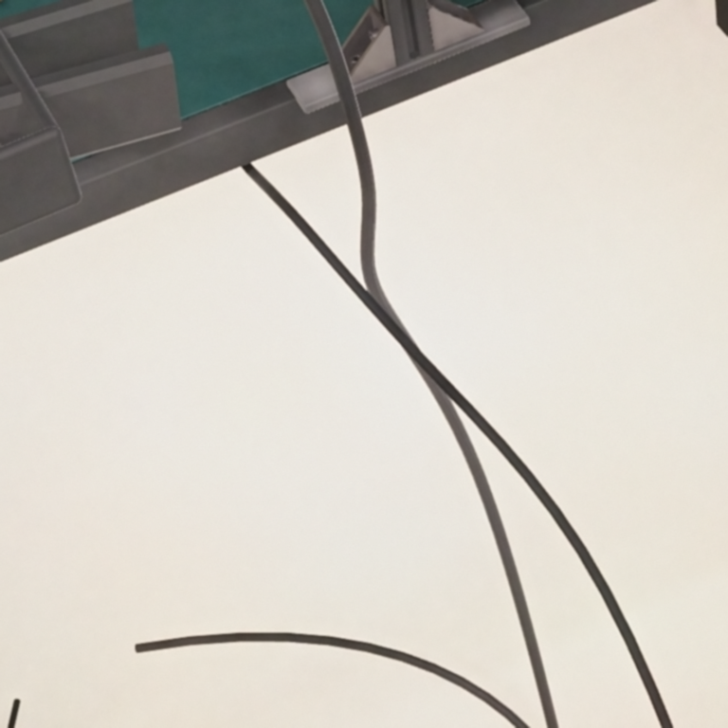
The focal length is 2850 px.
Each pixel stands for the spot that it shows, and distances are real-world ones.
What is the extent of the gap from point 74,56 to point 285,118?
0.342 m

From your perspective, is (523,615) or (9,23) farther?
(523,615)

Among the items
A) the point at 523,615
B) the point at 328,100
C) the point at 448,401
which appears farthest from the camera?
the point at 523,615

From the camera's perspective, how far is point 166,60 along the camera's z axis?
1003 mm

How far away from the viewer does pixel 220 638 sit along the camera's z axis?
206.1 centimetres

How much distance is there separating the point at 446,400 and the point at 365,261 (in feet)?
0.524

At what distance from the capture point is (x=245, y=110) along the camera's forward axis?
136.8 centimetres

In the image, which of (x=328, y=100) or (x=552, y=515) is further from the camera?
(x=328, y=100)

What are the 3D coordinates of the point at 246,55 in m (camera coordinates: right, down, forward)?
(-0.057, -0.151, 1.393)

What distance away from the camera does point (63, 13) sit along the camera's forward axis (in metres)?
1.028

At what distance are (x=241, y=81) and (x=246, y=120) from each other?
26mm

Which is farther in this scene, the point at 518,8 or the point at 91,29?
the point at 518,8

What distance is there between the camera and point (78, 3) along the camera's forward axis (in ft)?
3.380

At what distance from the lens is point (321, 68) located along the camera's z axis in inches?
54.20

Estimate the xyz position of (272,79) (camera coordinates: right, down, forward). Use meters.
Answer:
(-0.044, -0.138, 1.378)

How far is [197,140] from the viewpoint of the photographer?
1360mm

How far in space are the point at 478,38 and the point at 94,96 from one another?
41.1 centimetres

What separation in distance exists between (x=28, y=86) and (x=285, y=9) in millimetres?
437

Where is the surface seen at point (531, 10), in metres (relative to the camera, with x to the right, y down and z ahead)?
(0.082, -0.173, 1.394)

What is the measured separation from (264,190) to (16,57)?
0.359 metres

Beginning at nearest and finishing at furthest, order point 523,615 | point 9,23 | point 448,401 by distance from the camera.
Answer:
point 9,23 → point 448,401 → point 523,615

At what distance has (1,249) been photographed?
1354mm

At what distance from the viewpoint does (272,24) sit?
4.615 feet
